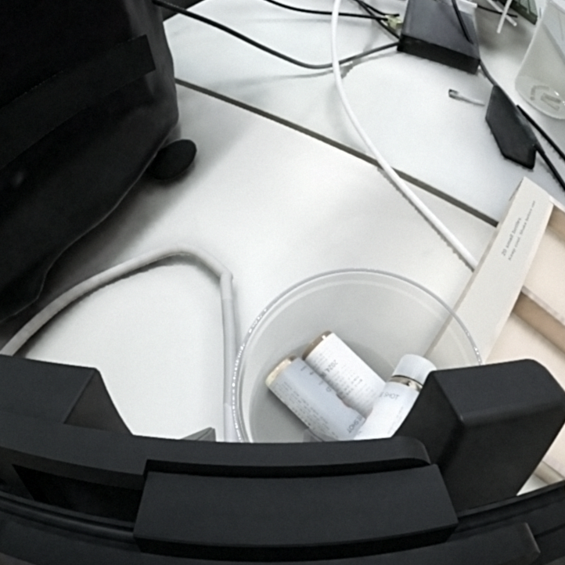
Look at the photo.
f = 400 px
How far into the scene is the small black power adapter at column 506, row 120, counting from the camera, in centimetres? 37.2
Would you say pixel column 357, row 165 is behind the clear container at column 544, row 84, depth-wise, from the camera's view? Nope.
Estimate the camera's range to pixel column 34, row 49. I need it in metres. 0.162
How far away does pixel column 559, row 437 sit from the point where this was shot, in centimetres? 21.7
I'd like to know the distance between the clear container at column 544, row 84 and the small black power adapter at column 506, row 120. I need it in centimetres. 9.3
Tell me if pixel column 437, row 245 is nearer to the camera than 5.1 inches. Nope.
